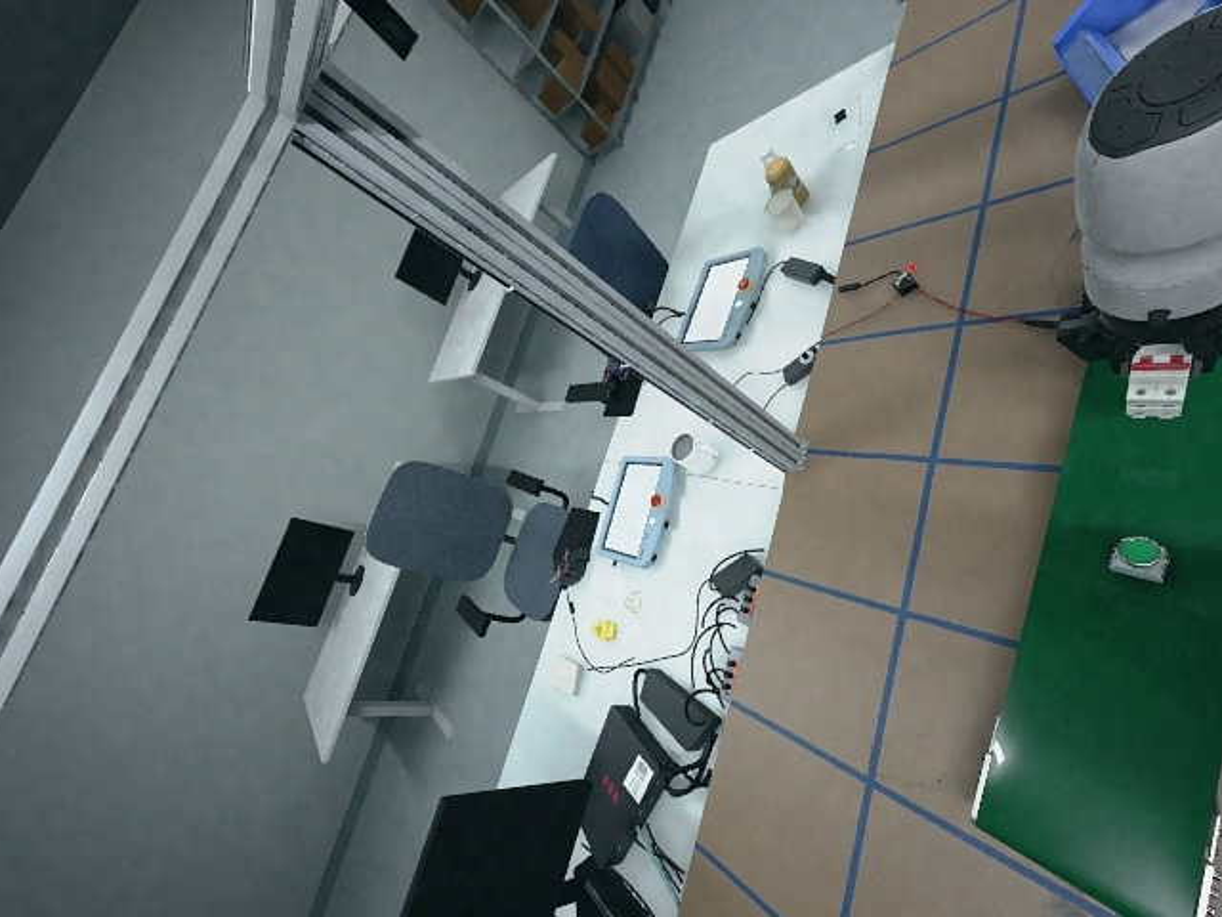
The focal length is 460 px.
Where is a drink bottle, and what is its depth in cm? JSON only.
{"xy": [779, 167], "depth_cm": 114.4}
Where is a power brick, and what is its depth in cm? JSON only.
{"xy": [665, 690], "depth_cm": 99.0}
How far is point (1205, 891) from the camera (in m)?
0.407
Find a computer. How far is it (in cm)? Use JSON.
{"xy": [621, 765], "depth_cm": 98.2}
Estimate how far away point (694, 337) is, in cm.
133.1
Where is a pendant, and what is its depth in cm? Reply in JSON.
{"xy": [634, 514], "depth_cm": 125.7}
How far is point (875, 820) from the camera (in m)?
0.638
